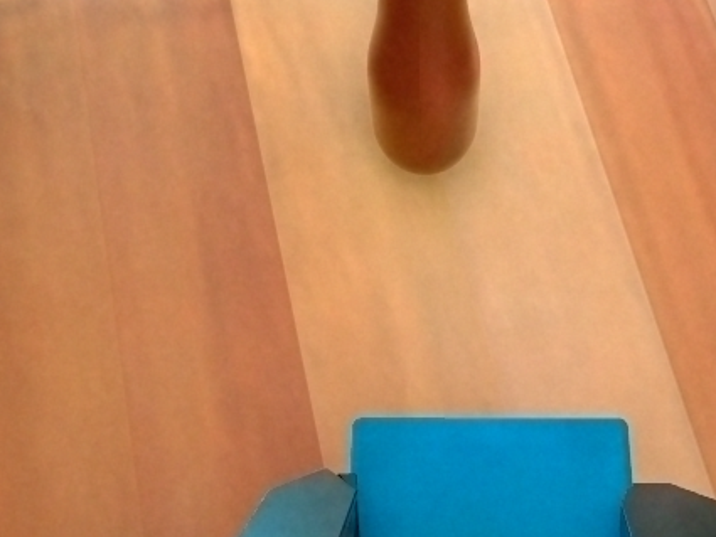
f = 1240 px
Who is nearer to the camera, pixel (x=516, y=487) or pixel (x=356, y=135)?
pixel (x=516, y=487)
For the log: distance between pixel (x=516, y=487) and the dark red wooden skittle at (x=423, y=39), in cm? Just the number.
8.4
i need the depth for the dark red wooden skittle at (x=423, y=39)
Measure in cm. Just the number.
18.7
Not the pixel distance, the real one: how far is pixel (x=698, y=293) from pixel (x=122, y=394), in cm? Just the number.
9.8
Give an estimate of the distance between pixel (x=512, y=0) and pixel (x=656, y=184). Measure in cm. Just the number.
4.8
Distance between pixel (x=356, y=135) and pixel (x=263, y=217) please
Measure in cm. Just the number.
2.3
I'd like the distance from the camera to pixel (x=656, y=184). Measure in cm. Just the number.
21.9
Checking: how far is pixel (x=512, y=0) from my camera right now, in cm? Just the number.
23.9
